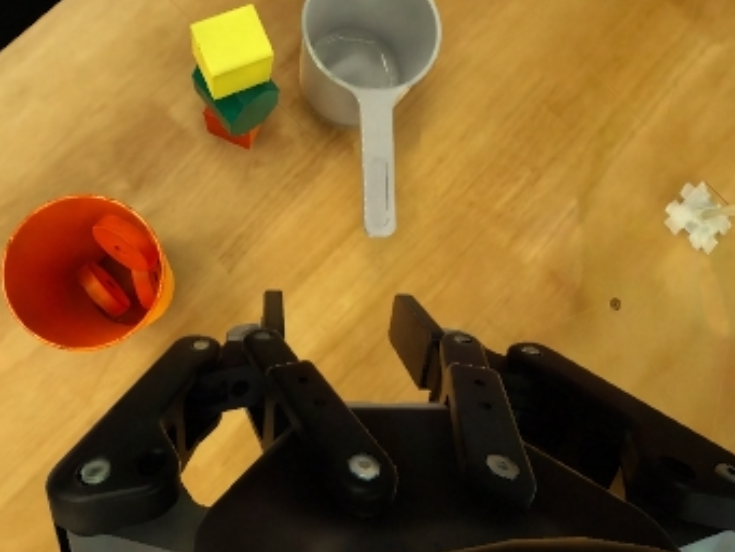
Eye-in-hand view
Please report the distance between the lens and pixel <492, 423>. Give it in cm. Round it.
around 9 centimeters
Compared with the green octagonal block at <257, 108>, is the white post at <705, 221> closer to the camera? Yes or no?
no
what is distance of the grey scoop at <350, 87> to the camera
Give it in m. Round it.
around 0.25 meters
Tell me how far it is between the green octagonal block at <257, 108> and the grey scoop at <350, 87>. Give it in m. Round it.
around 0.06 meters
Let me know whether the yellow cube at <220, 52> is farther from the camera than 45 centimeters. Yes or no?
no
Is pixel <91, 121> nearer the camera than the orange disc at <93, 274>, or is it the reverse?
the orange disc at <93, 274>
